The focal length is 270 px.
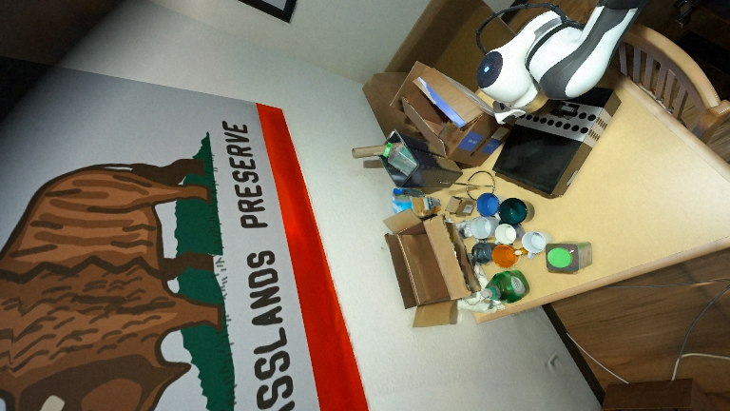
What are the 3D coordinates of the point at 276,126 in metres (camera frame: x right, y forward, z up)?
(-0.392, 1.181, 0.350)

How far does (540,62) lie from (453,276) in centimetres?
67.0

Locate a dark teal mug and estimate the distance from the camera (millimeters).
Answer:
(524, 210), 1059 millimeters

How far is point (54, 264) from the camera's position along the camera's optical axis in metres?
0.57

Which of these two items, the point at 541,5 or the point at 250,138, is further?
the point at 250,138

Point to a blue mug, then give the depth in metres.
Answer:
(485, 205), 1.167 metres

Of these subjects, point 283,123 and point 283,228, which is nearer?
point 283,228

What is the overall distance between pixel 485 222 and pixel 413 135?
1.992 ft

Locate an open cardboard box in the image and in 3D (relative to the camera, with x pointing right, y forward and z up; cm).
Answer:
(444, 261), at (28.4, 96.0, -19.9)

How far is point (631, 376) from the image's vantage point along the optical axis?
4.474 ft

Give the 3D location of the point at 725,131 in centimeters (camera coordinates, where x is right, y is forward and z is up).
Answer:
(156.0, 115.8, 31.9)

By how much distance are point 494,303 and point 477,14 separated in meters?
1.58

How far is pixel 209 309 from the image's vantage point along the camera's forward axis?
2.204ft

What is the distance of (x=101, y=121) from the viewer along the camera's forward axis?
2.561ft

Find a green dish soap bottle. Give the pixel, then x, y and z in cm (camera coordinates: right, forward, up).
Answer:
[512, 289], at (52.5, 95.1, -29.9)

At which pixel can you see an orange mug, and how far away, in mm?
(508, 251), 1102 mm

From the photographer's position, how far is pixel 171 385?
0.56 m

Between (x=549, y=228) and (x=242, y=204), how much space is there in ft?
3.60

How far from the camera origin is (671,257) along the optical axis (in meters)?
0.76

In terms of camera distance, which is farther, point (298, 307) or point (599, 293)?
point (599, 293)

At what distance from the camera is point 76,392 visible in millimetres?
491

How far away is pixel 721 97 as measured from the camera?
46.00 inches
